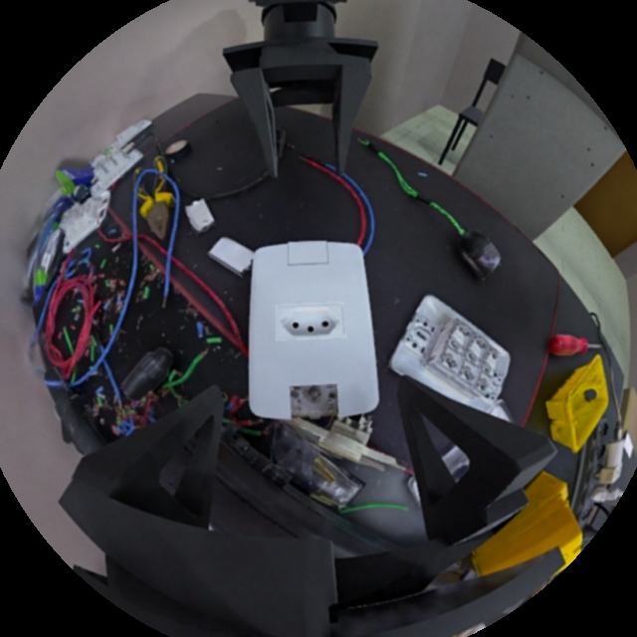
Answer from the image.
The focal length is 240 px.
The black cylinder at (148,367) — left of the gripper or not?
yes

Which one is the hand closer to, the white wall socket at (304,360) or the clear bag at (303,471)?
the white wall socket

In the tool frame, what is the left/right and up/down move toward pixel (328,396)? No need to be exact.
right by 1 cm, down by 2 cm

Along the gripper's axis, how far is the black cylinder at (148,367) ahead of the jaws? No need to be exact.
5 cm

Test item: indicate whether pixel (327,223) is located left or right of the gripper.
right

What is the depth value of pixel (328,396)? No need to be exact.
14 cm

In this picture, how far from the camera is pixel (327,223)? No need to be exact.
23 cm

